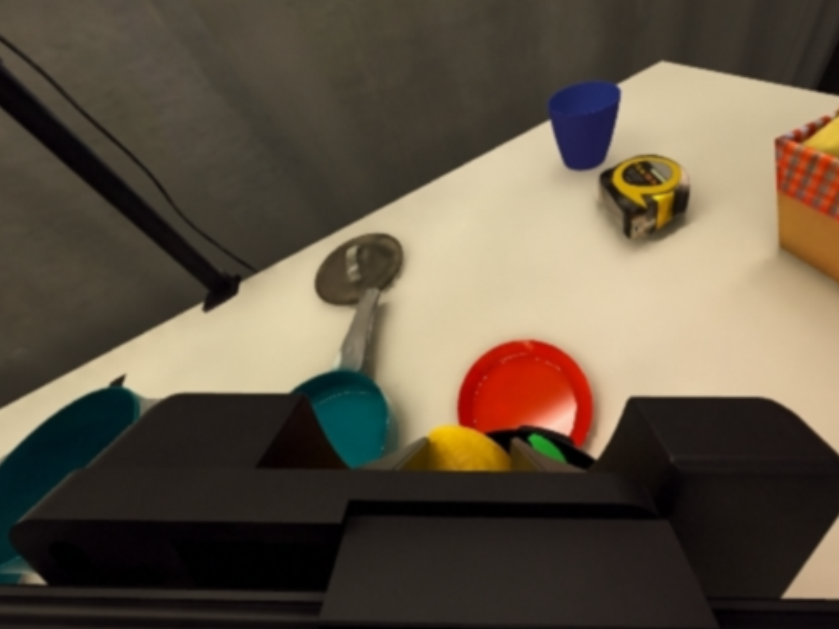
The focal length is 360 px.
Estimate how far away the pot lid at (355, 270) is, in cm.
41.3
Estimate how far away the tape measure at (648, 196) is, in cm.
36.0
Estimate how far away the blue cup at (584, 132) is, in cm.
41.8
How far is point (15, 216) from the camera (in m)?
0.549
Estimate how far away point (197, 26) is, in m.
0.522
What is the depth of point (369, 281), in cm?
39.2
